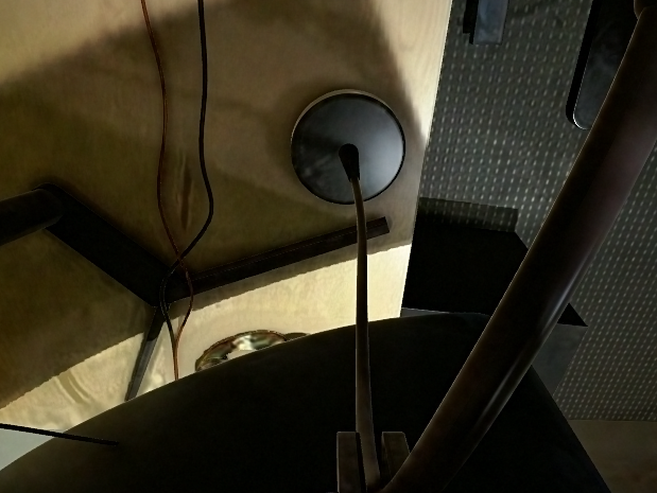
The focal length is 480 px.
Along the camera's viewing axis, the black gooseneck desk lamp seen at (329, 134) is 47.9 cm out.
The surface at (297, 217) has a depth from the camera of 55.0 cm.
Going straight from the surface at (113, 101) to the surface at (469, 56) covers 95.6 cm.
The additional distance from the camera to the surface at (485, 163), beyond the surface at (88, 150), is 81.2 cm.
